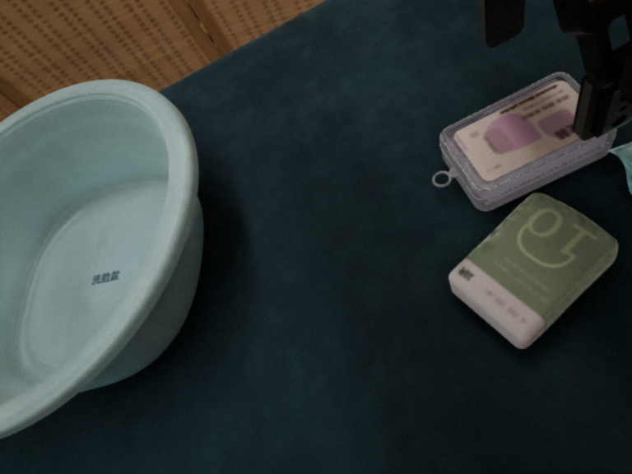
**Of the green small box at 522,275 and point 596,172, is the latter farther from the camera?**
Yep.

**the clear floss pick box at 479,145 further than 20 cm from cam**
Yep.

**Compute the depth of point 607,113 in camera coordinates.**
19.2 cm.

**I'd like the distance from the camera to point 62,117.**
36.6 cm.

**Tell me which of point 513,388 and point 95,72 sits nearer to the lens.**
Point 513,388.

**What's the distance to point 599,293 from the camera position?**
24.3 cm.

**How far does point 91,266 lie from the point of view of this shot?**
37.6 cm.

